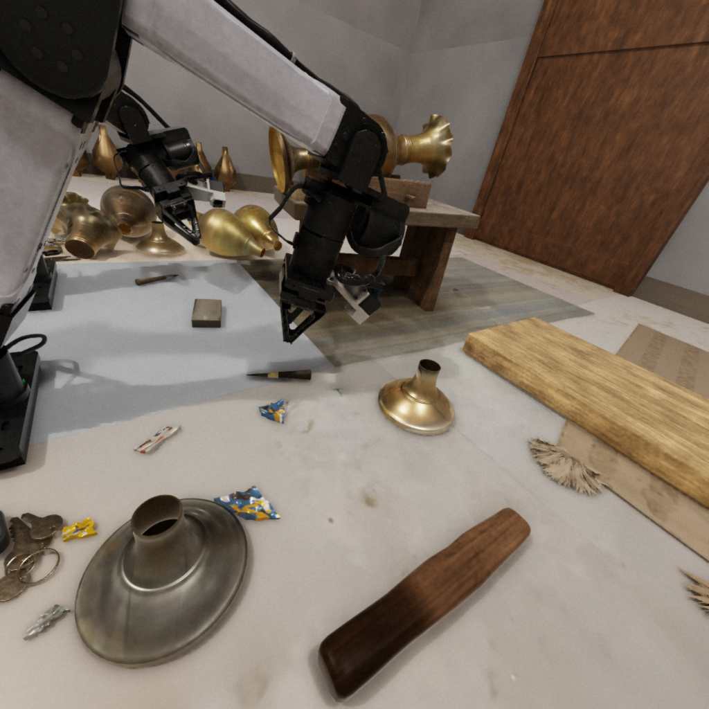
i need the depth for the brown wooden bar near (x=342, y=656)
A rough figure will do.
around 23cm

If you stretched a string from the brown wooden bar near (x=342, y=656) straight to the brown wooden bench near (x=433, y=228), how long would it be? A rough figure will do.
around 84cm

From the camera, how far is the brown wooden bench near (x=433, y=228)? A rough figure will do.
around 84cm

What's the camera depth reading for point (x=16, y=509)? A rough figure will do.
around 30cm

Calculate the distance from point (x=354, y=112) to point (x=16, y=509). A rough figure will do.
around 50cm

